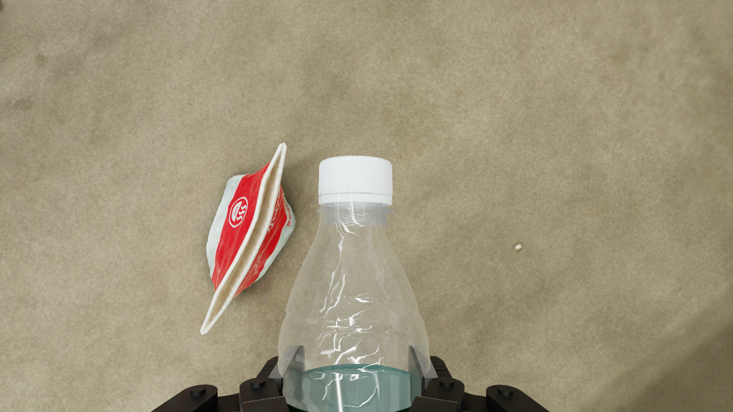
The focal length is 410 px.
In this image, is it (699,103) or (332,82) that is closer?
(332,82)

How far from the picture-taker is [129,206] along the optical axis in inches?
16.65

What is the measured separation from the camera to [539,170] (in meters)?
0.462

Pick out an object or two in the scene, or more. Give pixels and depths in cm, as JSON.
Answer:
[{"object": "squashed red paper container", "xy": [232, 255], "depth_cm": 36.5}, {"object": "clear plastic bottle", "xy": [360, 359], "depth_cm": 13.3}]

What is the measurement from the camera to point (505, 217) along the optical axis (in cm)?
45.6

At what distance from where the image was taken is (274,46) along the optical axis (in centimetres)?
44.2

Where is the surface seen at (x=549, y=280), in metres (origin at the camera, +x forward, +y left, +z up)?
(0.458, -0.207, -0.084)

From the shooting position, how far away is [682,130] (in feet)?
1.570

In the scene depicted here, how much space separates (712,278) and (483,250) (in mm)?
279

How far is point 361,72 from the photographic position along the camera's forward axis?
0.449 metres

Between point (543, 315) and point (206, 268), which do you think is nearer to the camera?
point (206, 268)

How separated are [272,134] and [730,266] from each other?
0.552 meters

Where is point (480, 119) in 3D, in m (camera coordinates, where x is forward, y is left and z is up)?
(0.458, -0.129, 0.098)

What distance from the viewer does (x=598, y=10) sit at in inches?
18.72

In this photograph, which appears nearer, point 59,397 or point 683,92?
point 59,397

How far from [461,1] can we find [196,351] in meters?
0.482

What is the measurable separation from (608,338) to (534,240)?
0.463 feet

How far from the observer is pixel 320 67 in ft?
1.461
